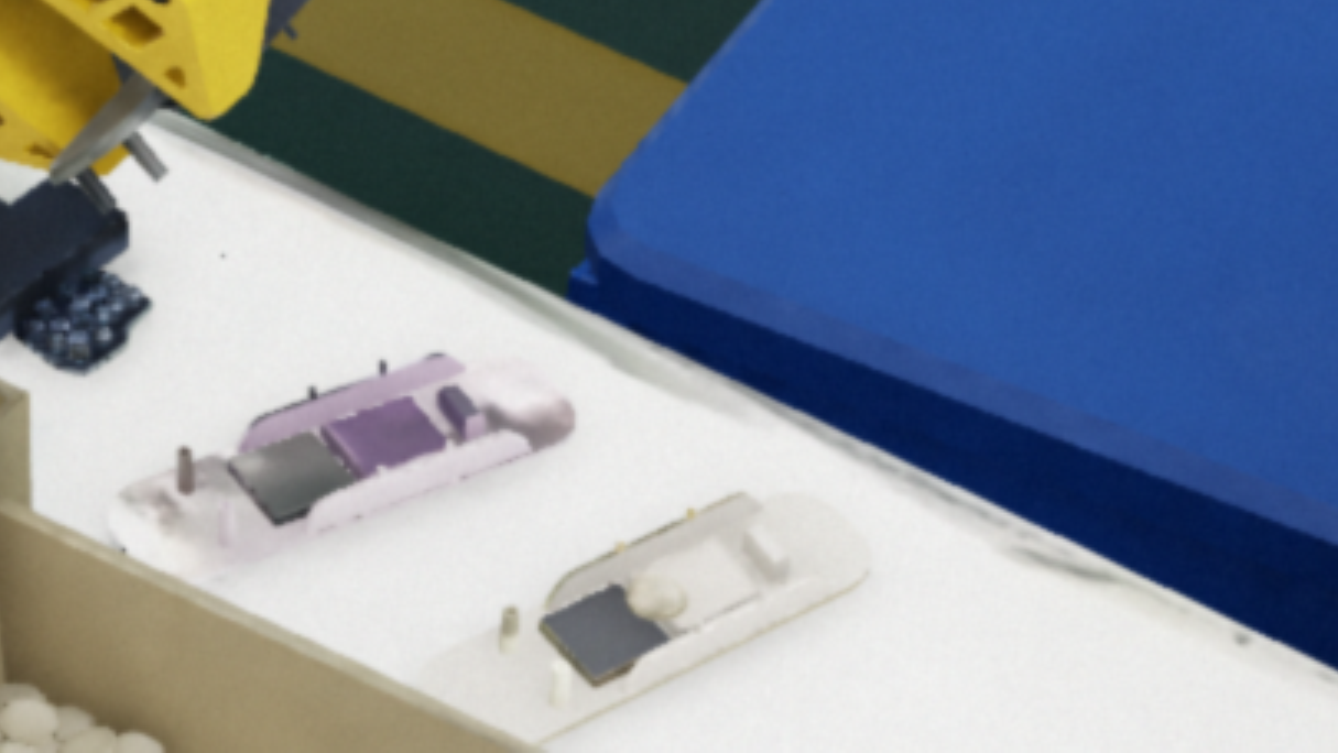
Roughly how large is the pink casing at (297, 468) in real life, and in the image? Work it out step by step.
True size ≈ 10.1 cm
Edges: (112, 538), (547, 376)
Size in the image = sqrt((547 - 112)^2 + (538 - 376)^2) = 464 px
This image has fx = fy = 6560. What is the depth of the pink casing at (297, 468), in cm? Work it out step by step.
Distance from the camera = focal length * true size / size in the image = 6560 * 10.1 / 464 = 142.8 cm
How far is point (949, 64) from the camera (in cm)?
198.8
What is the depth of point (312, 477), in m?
1.35
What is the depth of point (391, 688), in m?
1.23
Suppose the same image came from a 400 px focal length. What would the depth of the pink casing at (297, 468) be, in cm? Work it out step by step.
Distance from the camera = focal length * true size / size in the image = 400 * 10.1 / 464 = 8.7 cm
